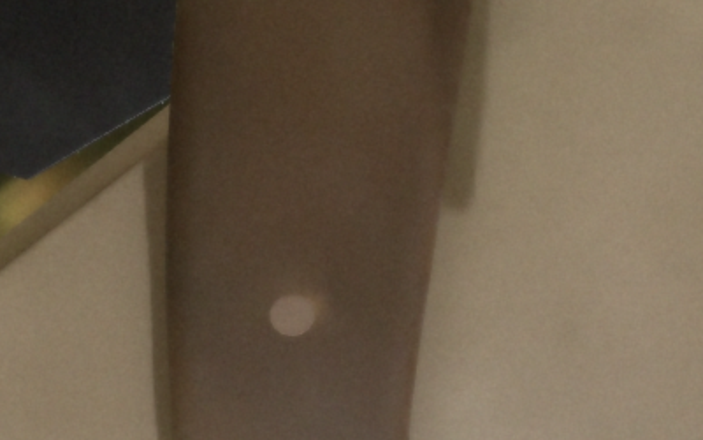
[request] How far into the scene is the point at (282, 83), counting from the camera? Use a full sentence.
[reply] The picture puts the point at (282, 83) at a depth of 9.3 cm.
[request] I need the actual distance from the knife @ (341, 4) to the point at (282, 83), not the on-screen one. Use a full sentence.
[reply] distance from the knife @ (341, 4) to the point at (282, 83) is roughly 1.0 cm
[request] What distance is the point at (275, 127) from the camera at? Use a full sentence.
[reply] The point at (275, 127) has a depth from the camera of 9.5 cm.
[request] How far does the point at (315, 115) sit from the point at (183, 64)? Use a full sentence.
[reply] Between the point at (183, 64) and the point at (315, 115), the distance is 1.5 cm.
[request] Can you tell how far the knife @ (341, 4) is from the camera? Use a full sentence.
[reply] The range from the camera to the knife @ (341, 4) is 9.1 cm.
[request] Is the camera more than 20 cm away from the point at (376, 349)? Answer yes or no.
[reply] No.
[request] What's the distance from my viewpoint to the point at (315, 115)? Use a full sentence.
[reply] The z-distance from the camera to the point at (315, 115) is 9.5 cm.
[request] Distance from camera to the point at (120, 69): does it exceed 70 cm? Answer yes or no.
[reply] Yes.
